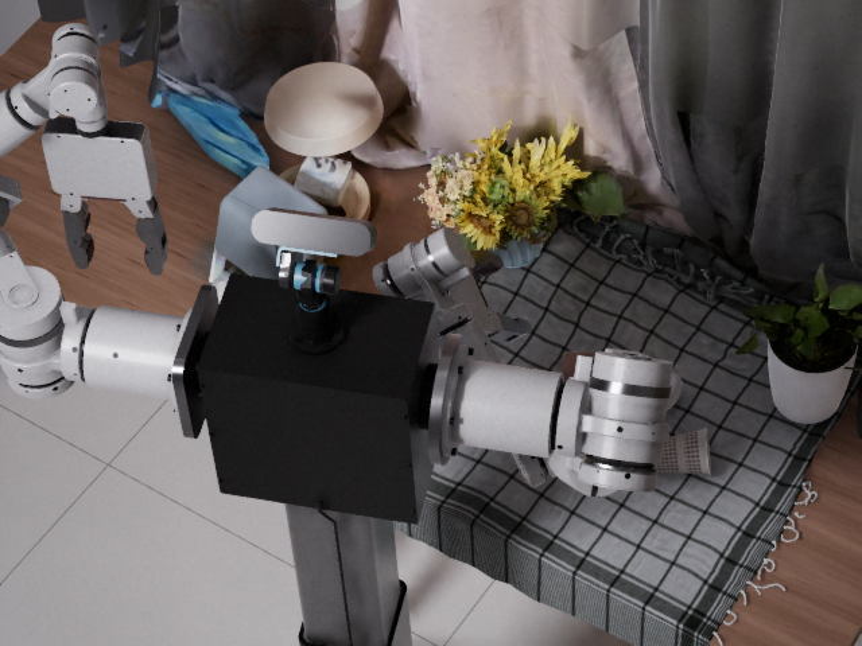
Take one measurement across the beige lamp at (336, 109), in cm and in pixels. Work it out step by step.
Real size ≈ 19.6 cm
Endpoints: (265, 109), (383, 109)
Size in the image = 383 - 265 = 118 px
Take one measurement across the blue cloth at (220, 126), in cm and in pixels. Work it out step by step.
Real size ≈ 8.8 cm
Endpoints: (200, 145), (236, 113)
Size in the image = √((236 - 200)² + (145 - 113)²) = 48 px
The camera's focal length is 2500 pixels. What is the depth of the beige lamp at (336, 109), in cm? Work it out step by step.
Distance from the camera = focal length · real size / size in the image = 2500 · 19.6 / 118 = 415.3 cm
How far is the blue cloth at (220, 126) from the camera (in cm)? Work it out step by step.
Distance from the camera = focal length · real size / size in the image = 2500 · 8.8 / 48 = 458.3 cm
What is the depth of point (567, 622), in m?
4.706
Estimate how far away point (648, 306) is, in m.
4.221
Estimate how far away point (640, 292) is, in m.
4.239
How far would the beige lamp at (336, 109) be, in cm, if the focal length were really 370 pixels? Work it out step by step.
Distance from the camera = focal length · real size / size in the image = 370 · 19.6 / 118 = 61.5 cm
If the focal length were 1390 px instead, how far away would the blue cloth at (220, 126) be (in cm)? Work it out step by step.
Distance from the camera = focal length · real size / size in the image = 1390 · 8.8 / 48 = 254.8 cm
